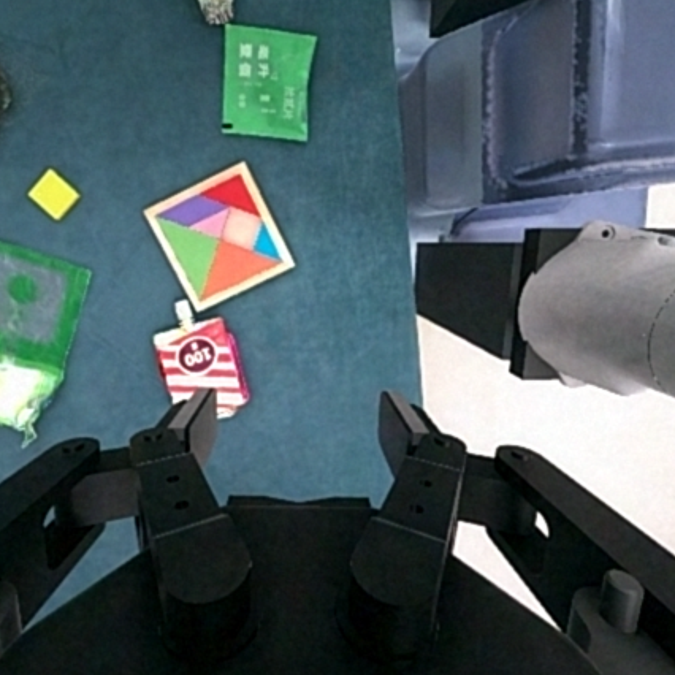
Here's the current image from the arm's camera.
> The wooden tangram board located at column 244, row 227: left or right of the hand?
left
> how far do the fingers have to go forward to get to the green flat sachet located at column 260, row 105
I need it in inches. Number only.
10.9
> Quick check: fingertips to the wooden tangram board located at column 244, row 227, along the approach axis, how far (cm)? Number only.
28.3
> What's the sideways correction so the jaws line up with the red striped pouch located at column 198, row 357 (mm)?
left: 108
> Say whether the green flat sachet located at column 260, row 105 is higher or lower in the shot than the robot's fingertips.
higher
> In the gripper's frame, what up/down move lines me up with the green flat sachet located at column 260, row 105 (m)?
up: 0.204
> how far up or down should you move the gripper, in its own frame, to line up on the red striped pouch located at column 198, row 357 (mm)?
down: 52
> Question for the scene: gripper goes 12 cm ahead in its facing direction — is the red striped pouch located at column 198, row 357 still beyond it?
yep
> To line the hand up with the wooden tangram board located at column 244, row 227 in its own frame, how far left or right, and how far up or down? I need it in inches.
left: 2.3 / up: 3.4
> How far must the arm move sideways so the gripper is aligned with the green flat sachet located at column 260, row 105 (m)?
left: 0.038
